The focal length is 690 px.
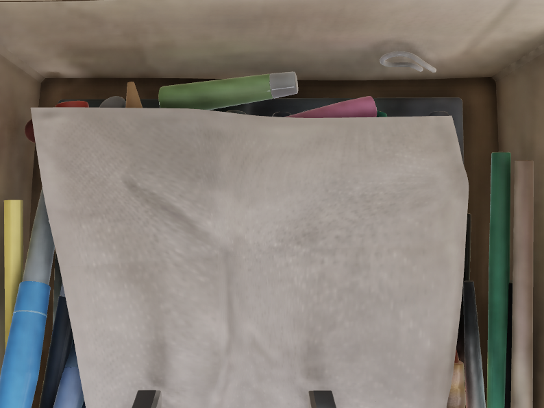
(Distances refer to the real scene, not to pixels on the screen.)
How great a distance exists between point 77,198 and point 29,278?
32 millimetres

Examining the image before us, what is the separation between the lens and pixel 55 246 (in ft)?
0.740

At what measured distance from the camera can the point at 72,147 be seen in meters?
0.224

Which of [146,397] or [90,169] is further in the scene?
[90,169]

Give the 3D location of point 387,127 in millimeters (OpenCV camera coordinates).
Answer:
(38, -25, 225)

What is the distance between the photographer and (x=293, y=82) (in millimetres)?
237

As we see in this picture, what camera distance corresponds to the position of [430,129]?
22.6 cm

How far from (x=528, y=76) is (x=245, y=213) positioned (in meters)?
0.123

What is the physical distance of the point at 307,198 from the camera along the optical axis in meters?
0.220

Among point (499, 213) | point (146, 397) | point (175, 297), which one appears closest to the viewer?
point (146, 397)

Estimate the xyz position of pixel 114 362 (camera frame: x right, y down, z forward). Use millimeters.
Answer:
(-50, 51, 219)

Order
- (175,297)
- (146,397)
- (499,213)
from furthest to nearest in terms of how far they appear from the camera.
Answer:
(499,213) → (175,297) → (146,397)

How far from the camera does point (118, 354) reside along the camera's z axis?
219mm

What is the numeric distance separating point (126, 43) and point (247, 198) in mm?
70

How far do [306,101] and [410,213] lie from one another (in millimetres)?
79

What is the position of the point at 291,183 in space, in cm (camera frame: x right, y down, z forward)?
(0.6, -0.7, 21.9)

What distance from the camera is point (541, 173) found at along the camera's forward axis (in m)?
0.249

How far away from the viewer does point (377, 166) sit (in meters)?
0.222

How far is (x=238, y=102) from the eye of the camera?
24.2 cm

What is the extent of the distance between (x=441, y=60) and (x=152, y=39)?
0.110 meters

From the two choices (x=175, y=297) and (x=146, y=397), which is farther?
(x=175, y=297)

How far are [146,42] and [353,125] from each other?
7.6 centimetres

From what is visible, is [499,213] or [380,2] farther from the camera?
[499,213]
